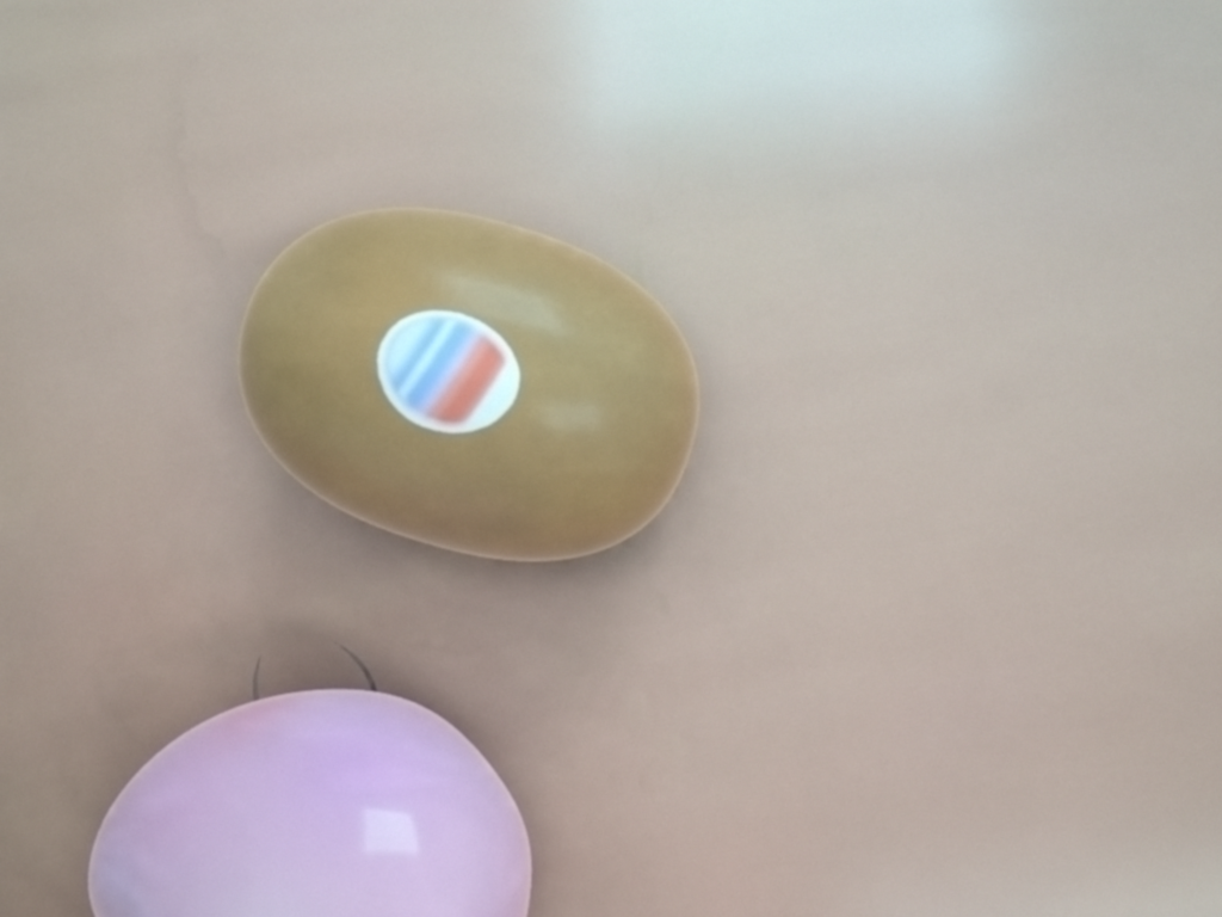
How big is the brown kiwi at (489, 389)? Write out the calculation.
True size ≈ 7.2 cm
Edges: (243, 319), (692, 447)
Size in the image = √((692 − 243)² + (447 − 319)²) = 467 px
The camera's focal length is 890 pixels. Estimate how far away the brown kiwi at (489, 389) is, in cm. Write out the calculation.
Distance = focal length × true size / size in the image = 890 × 7.2 / 467 = 13.7 cm
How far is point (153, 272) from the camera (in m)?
0.188
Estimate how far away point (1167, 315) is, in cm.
19.2
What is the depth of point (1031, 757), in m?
0.172
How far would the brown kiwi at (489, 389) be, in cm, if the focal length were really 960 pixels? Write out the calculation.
Distance = focal length × true size / size in the image = 960 × 7.2 / 467 = 14.8 cm
